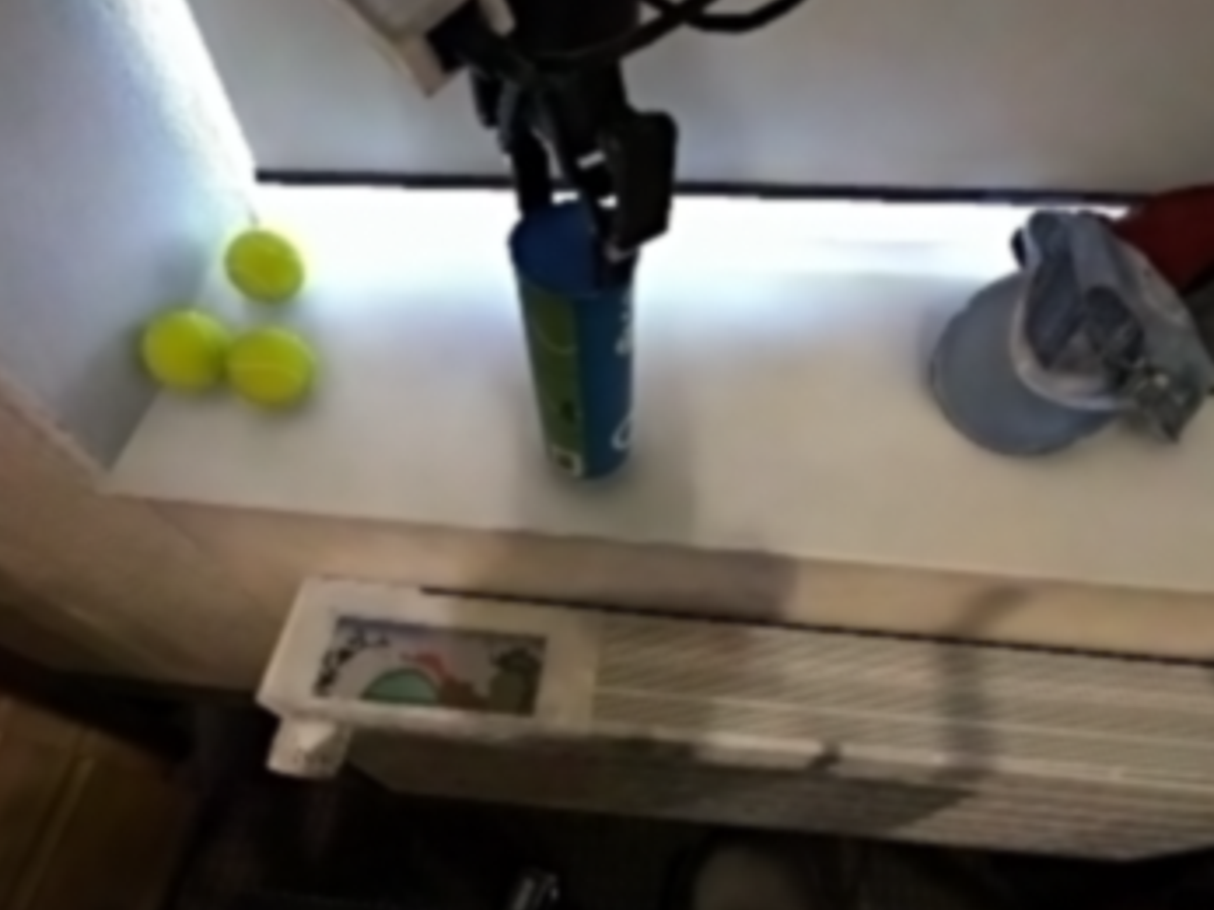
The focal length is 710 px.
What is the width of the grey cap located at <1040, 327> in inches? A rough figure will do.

That'd be about 9 in.

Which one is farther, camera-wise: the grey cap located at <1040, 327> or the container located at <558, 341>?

The grey cap.

